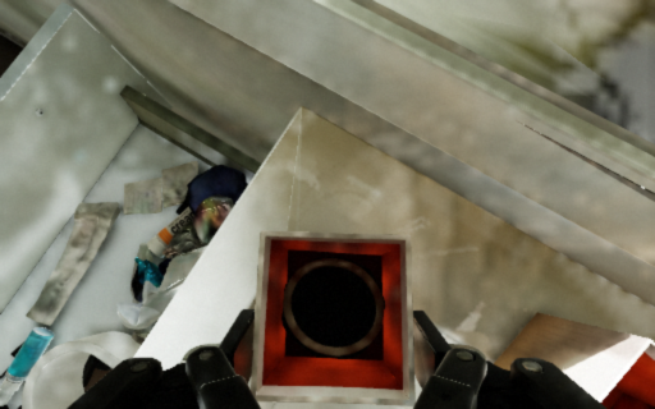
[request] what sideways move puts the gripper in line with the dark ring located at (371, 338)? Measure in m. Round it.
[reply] 0.02 m to the right
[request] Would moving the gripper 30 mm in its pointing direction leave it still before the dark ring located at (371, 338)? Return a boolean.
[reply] false
